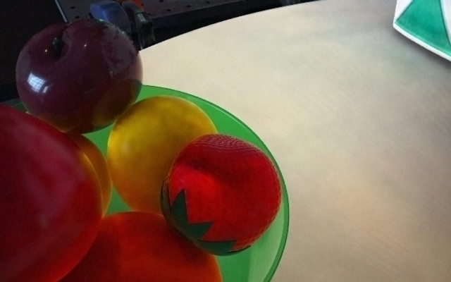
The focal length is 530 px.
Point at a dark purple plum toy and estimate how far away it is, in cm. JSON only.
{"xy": [68, 58], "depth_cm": 21.2}
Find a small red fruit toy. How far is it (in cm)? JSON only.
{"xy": [209, 186], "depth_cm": 18.5}
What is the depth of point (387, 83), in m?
0.418
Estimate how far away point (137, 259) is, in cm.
19.5
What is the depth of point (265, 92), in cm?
40.7
